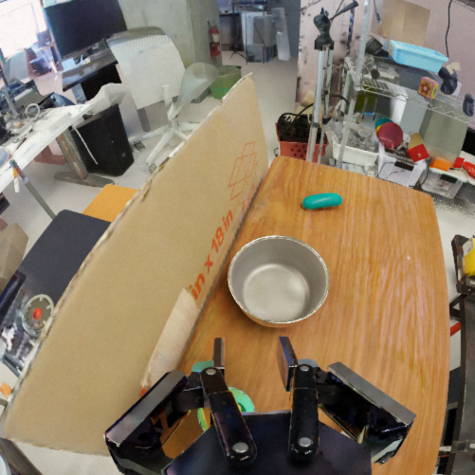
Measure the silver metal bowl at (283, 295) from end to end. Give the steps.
Actual span ~ 11.7 cm
Endpoints: (240, 307), (316, 250)
Span in pixels = sqrt((316 - 240)**2 + (307 - 250)**2) = 95 px
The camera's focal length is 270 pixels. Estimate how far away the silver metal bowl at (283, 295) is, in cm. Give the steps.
Depth = focal length * actual span / span in pixels = 270 * 11.7 / 95 = 33.3 cm
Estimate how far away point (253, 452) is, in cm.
7.8
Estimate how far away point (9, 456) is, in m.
0.355
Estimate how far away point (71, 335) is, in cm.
18.0
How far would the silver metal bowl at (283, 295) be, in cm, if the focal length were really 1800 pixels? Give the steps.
Depth = focal length * actual span / span in pixels = 1800 * 11.7 / 95 = 221.7 cm
